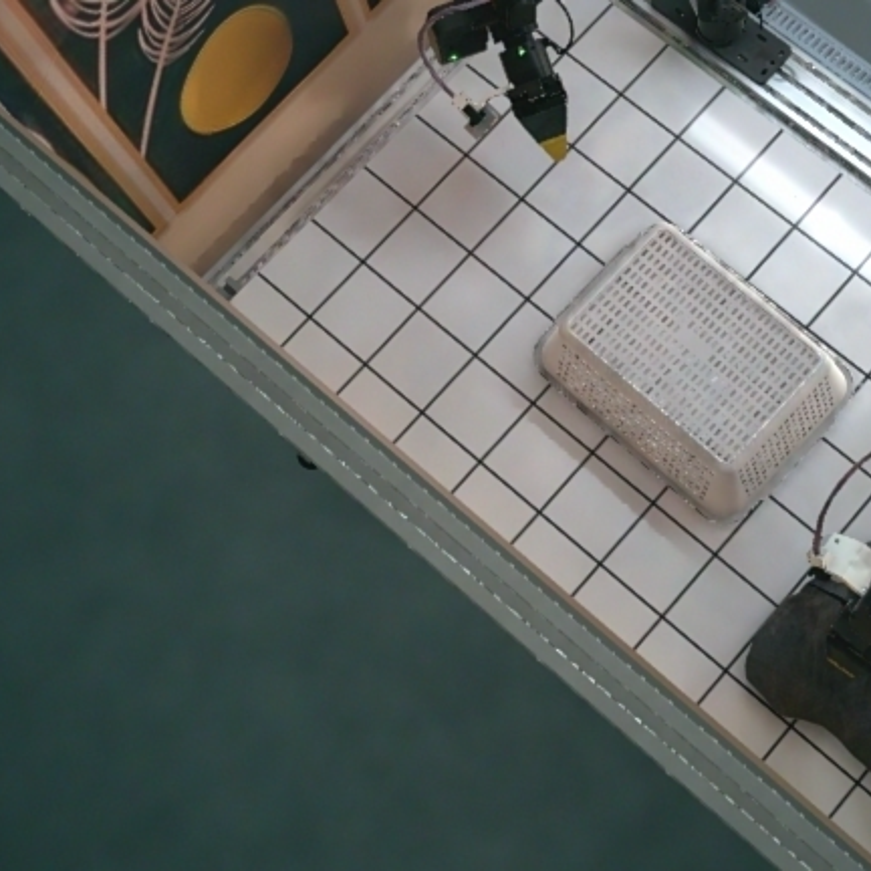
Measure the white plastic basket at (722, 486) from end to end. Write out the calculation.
Actual size ≈ 34.3 cm
Edges: (588, 281), (799, 461)
Apparent size = √((799 - 588)² + (461 - 281)²) = 277 px
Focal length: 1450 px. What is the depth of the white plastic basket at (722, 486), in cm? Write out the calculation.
Depth = focal length · actual size / apparent size = 1450 · 34.3 / 277 = 179.5 cm
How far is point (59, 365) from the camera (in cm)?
269.8
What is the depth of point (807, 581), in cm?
175.4
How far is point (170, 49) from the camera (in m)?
1.593
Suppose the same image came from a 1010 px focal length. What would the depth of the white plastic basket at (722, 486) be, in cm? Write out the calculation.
Depth = focal length · actual size / apparent size = 1010 · 34.3 / 277 = 125.1 cm
